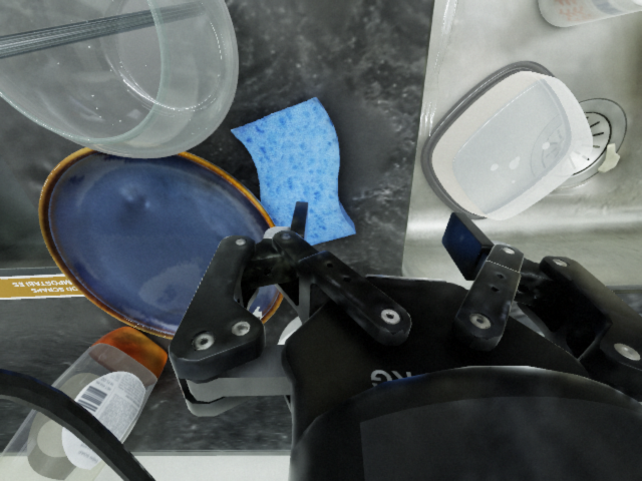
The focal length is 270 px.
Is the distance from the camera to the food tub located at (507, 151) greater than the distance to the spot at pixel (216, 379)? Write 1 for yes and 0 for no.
1

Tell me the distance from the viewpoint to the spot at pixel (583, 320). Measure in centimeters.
9.4cm

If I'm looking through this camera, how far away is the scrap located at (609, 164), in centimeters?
37.5cm

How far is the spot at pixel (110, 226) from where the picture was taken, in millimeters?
257mm

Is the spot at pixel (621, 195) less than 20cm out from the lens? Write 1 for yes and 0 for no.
0

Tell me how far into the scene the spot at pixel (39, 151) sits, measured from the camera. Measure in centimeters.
23.4cm

